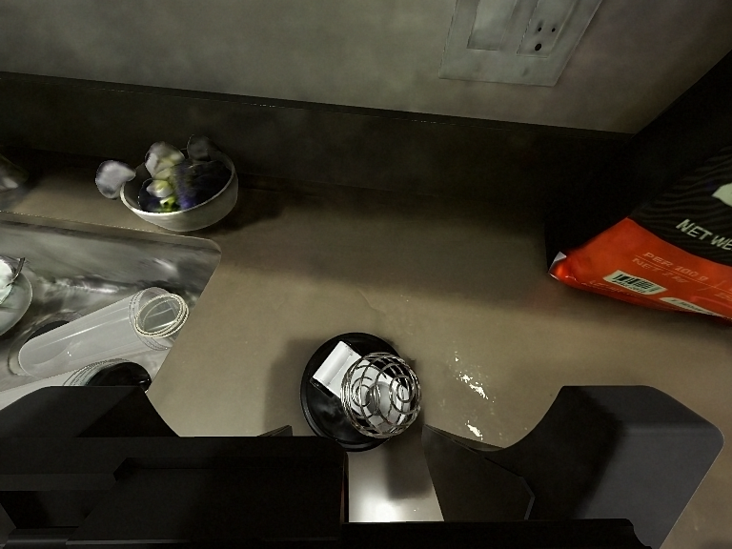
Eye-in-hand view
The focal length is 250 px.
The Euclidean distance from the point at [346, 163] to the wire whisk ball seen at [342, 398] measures 0.30 metres.
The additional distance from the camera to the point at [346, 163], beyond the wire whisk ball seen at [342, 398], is 0.19 metres.
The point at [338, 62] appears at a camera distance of 0.28 metres.
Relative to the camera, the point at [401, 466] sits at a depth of 0.20 metres.
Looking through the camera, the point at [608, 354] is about 0.26 metres away.
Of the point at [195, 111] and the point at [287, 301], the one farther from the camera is the point at [195, 111].
